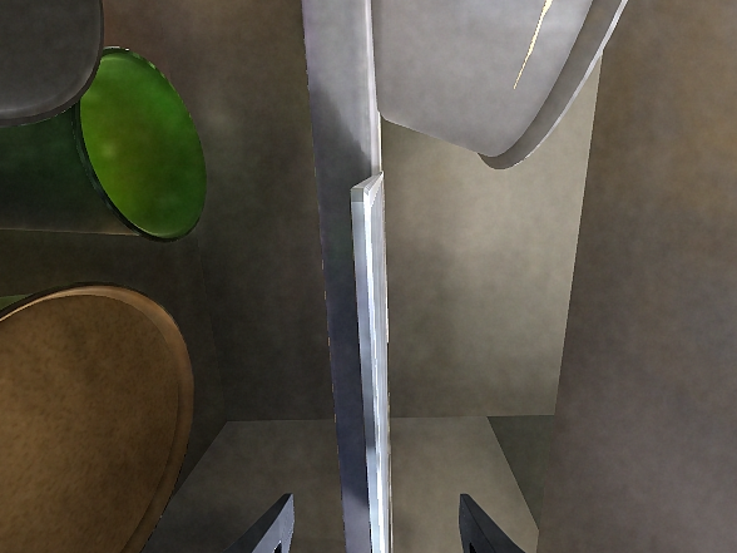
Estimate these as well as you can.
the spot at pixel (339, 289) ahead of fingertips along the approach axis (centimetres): 13.4
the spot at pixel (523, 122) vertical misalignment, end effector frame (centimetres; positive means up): +20.0
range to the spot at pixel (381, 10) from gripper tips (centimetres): 32.5
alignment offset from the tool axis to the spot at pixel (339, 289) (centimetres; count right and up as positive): [-3.1, +5.7]
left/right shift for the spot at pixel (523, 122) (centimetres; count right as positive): +13.5
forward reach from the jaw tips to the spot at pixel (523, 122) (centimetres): 22.4
